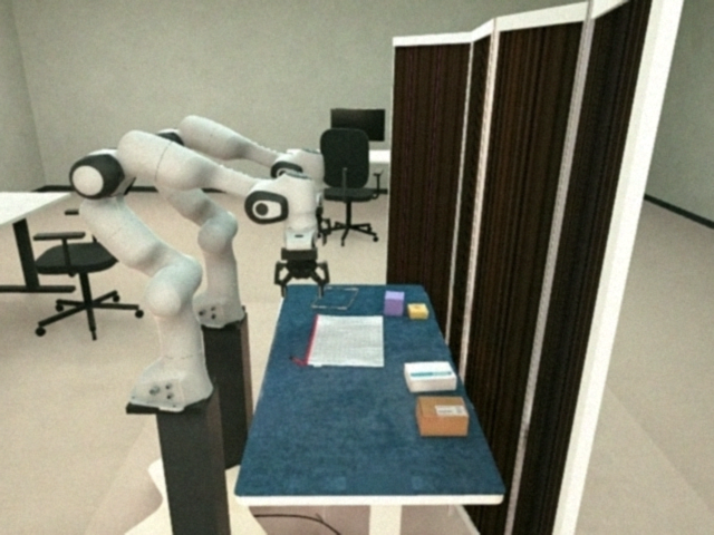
Of the two, the white mesh zipper bag at <335, 332> and the spot at <537, 489>, the farther is the white mesh zipper bag at <335, 332>.
Of the two, the spot at <223, 389> and the brown cardboard box at <453, 424>, the farther is the spot at <223, 389>.
Of the two, the purple block at <397, 298> and the spot at <532, 145>, the farther is the purple block at <397, 298>.
